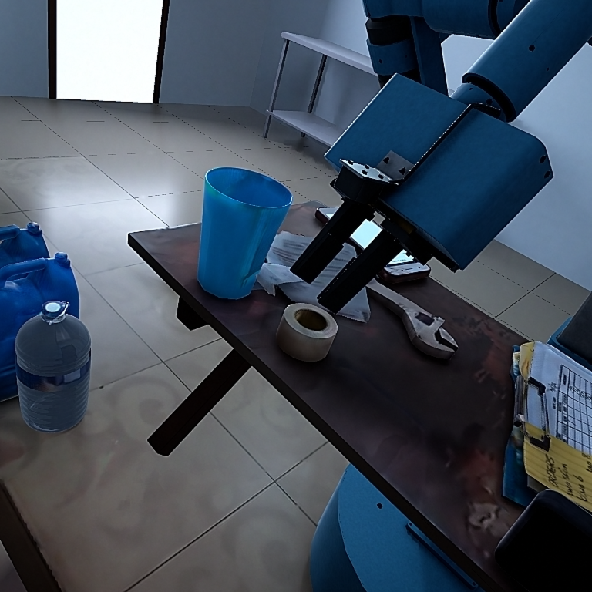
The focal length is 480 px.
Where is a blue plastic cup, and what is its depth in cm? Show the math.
Pixel: (243, 249)
Opposite edges: (240, 298), (250, 170)
Size in pixels = sqrt((250 - 240)**2 + (298 - 170)**2) = 128 px
Actual size ~ 11.2 cm
Depth = focal length * actual size / size in pixels = 480 * 11.2 / 128 = 42.0 cm
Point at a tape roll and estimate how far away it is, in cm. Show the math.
Pixel: (311, 337)
Opposite edges: (280, 321), (331, 343)
Size in pixels = sqrt((331 - 280)**2 + (343 - 321)**2) = 56 px
Actual size ~ 4.4 cm
Depth = focal length * actual size / size in pixels = 480 * 4.4 / 56 = 37.7 cm
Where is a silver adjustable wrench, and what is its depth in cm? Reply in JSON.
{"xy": [419, 334], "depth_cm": 45.0}
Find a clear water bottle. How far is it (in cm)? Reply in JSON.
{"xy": [61, 398], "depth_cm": 126.1}
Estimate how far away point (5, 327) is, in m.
1.246
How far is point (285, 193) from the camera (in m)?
0.410
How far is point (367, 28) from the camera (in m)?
0.588
